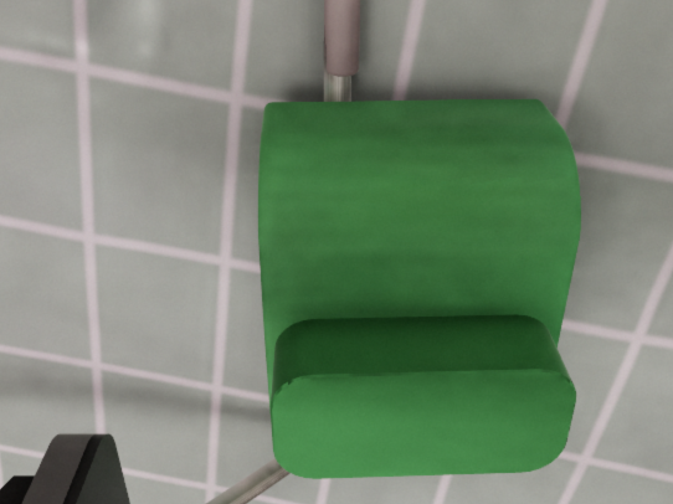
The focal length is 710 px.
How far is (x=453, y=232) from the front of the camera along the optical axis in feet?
0.458

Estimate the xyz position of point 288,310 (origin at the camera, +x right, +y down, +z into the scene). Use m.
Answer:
(-0.010, 0.012, 0.147)

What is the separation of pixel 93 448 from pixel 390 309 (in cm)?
7.0

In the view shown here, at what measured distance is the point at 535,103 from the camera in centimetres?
16.0

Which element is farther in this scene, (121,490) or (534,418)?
(534,418)

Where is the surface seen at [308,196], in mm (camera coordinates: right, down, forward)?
(-5, -11, 139)

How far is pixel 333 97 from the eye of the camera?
0.161 m

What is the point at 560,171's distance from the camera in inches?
5.52

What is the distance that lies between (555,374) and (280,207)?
6.2 cm

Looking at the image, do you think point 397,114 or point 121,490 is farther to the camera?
point 397,114

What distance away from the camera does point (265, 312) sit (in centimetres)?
14.8

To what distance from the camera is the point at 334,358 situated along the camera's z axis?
13.8 cm

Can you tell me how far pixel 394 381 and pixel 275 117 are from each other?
6.2 centimetres

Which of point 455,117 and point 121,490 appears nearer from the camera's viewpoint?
point 121,490

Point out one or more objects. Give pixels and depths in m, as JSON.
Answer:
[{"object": "green toy block", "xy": [364, 330], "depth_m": 0.145}]

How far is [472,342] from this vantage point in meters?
0.142

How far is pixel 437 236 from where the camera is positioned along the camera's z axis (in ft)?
0.458
